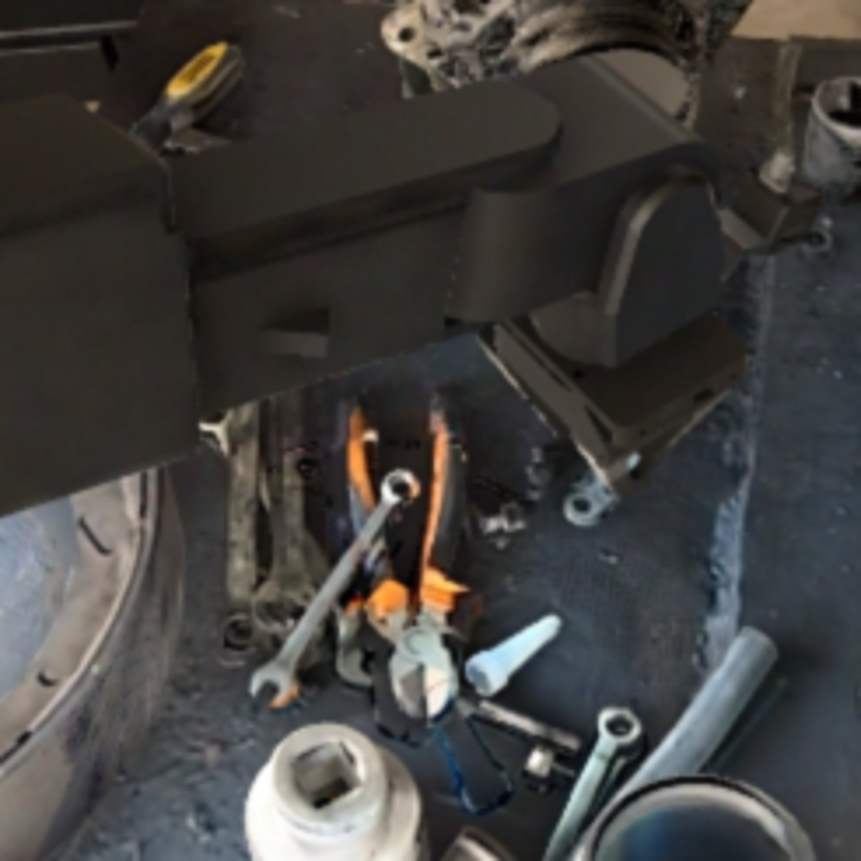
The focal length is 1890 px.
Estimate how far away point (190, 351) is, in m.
0.565
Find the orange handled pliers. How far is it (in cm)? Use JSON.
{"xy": [439, 638], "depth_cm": 77.6}
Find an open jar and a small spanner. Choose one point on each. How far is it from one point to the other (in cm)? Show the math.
Open jar: at (680, 852), depth ≈ 65.7 cm
Small spanner: at (285, 680), depth ≈ 77.2 cm
Gap in the image plane ≈ 14.2 cm
Depth gap = 77.2 - 65.7 = 11.5 cm
Straight-line distance = √(gap in the image plane² + depth gap²) = √(14.2² + 11.5²) = 18.3 cm
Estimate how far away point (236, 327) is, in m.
0.587
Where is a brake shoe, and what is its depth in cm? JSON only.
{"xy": [22, 803], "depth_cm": 70.4}
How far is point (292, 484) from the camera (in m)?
0.840
